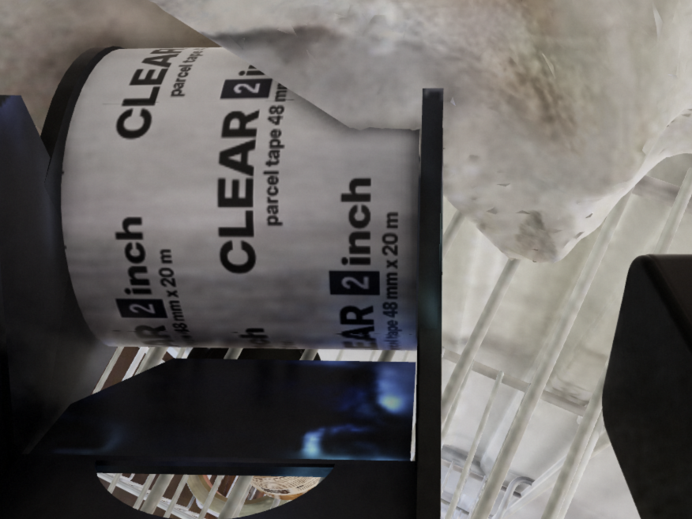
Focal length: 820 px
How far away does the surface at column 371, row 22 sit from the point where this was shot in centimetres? 9.7 centimeters
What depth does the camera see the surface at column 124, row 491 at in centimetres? 140.0 centimeters
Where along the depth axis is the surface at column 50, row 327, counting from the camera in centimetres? 11.2 centimeters
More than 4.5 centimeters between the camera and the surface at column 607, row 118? Yep
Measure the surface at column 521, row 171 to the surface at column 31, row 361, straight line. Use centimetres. 6.8 centimeters
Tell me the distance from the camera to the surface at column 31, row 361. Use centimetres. 10.7 centimeters
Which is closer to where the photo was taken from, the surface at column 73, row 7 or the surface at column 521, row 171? The surface at column 521, row 171
